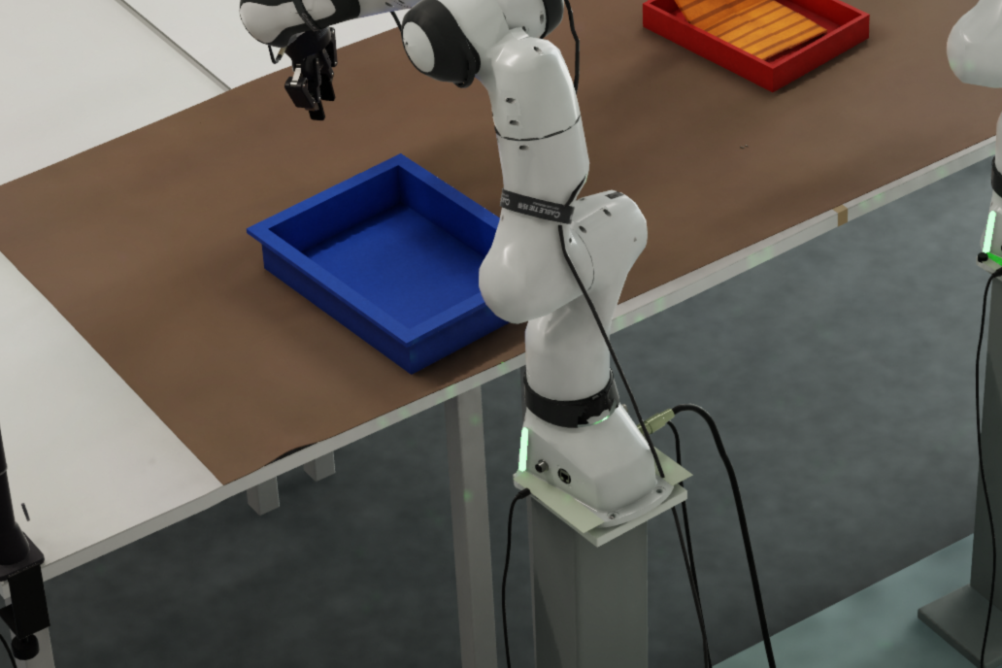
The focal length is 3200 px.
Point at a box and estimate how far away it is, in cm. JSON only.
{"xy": [811, 54], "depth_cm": 488.4}
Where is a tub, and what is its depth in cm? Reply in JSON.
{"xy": [380, 225], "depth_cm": 462.7}
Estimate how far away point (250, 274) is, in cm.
455.6
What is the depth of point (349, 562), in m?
5.181
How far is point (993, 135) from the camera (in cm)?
473.0
